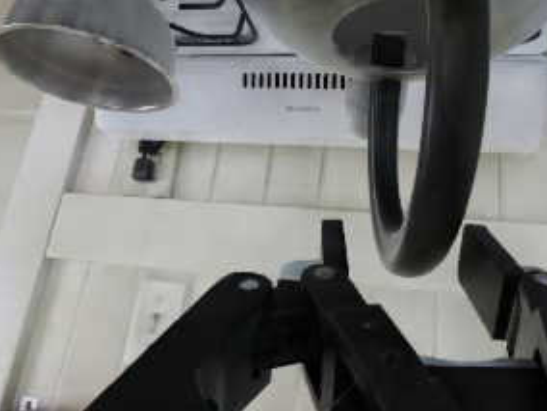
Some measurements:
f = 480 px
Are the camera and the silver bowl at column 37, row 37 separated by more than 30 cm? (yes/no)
Yes.
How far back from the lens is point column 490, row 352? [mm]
Its depth is about 577 mm.
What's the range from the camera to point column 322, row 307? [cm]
It's about 10.8 cm away.
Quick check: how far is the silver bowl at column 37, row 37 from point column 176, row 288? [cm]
Just about 36.1 cm.
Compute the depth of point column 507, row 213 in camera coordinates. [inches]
Around 24.1 in.
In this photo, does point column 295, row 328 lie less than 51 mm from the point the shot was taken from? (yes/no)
No.
